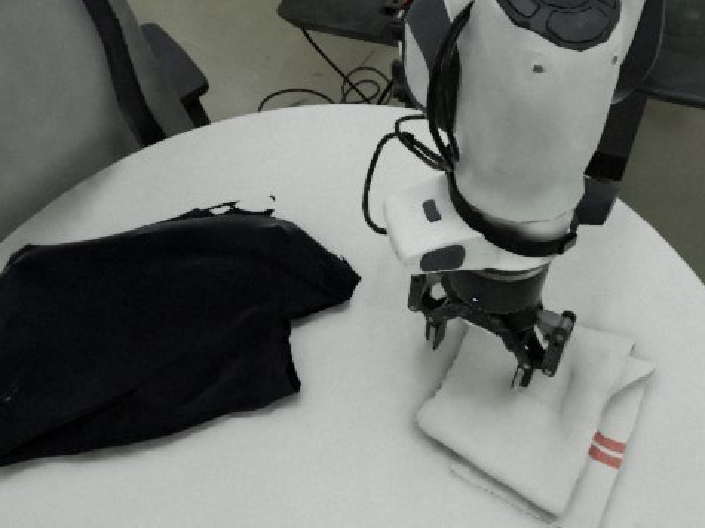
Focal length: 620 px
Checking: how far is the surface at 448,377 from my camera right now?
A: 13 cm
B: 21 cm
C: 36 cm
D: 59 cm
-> D
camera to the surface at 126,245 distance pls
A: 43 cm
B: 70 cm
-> B
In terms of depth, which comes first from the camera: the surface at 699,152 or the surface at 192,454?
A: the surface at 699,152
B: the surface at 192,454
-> B
